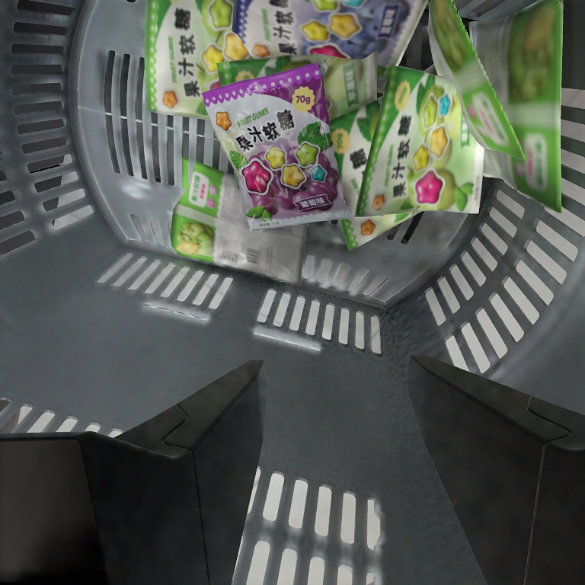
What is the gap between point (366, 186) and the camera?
34.7 centimetres

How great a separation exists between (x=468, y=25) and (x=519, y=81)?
9.6 cm

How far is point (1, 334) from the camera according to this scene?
31.1cm

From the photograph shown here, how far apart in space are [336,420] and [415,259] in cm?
19.0

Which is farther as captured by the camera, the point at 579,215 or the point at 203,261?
the point at 203,261

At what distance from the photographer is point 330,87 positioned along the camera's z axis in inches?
12.54

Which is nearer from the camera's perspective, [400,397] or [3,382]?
[3,382]

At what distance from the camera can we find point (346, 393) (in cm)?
33.0

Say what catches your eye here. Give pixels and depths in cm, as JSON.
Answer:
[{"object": "green candy packet", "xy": [411, 178], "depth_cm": 32.2}, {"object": "grey shopping basket", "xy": [49, 311], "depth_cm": 34.3}, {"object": "purple candy packet", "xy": [289, 130], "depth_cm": 31.8}]

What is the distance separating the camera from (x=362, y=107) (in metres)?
0.325

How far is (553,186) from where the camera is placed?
0.249 metres

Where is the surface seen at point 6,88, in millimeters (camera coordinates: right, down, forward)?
(-224, -160, 312)

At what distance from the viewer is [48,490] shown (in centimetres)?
3.4

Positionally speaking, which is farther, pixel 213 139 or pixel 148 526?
pixel 213 139

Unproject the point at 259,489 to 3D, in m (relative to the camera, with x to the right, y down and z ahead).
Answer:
(-0.021, 0.126, 0.255)

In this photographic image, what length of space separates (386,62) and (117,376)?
32.2 centimetres

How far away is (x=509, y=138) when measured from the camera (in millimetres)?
260

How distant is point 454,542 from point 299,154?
0.291 meters
